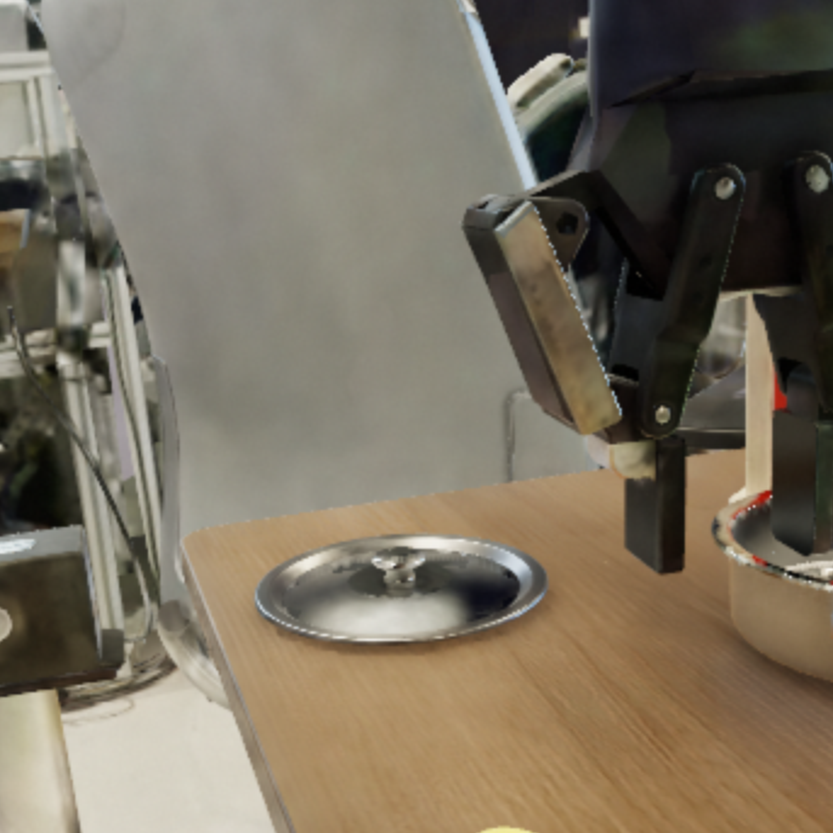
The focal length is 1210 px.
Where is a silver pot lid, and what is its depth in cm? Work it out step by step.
Position in the image: (346, 574)
Edge pixels: (255, 590), (548, 590)
Size in pixels = 548 - 255 = 293 px
True size ~ 9.8 cm
Distance = focal length * true size / size in pixels = 1210 * 9.8 / 293 = 40.5 cm
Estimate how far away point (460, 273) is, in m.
0.826
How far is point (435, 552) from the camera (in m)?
0.439
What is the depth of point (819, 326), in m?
0.304
